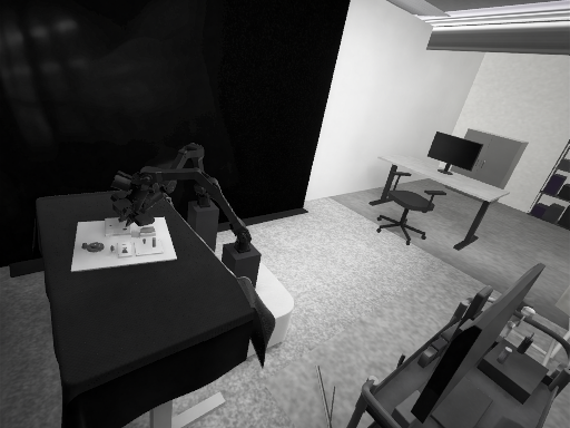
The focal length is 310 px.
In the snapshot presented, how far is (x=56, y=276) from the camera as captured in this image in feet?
3.68

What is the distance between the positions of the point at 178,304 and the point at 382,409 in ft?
2.44

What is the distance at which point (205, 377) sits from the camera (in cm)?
112.2

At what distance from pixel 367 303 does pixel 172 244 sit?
5.803 feet

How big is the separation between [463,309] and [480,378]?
10.35 inches

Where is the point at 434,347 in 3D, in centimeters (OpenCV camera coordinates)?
(52.0, 46.2, 106.1)

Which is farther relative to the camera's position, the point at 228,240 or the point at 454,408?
the point at 228,240

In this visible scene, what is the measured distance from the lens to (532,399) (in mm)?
1007

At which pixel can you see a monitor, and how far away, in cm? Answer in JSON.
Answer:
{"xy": [448, 380], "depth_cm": 67.8}

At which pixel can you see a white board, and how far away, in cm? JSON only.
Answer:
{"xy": [134, 242], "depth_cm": 138.5}

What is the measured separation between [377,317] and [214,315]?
172.3 centimetres

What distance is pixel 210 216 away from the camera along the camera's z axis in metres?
1.84

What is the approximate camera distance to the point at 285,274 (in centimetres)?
270.1

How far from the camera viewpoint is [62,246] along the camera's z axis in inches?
50.22

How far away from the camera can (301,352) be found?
78.36 inches

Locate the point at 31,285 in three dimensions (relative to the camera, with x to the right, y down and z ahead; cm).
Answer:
(-172.4, 48.9, 207.9)

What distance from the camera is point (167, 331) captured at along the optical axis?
39.35 inches

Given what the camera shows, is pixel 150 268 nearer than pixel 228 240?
Yes

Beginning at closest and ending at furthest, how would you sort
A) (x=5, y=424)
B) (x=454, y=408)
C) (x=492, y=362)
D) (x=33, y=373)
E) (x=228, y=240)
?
(x=454, y=408)
(x=492, y=362)
(x=5, y=424)
(x=33, y=373)
(x=228, y=240)
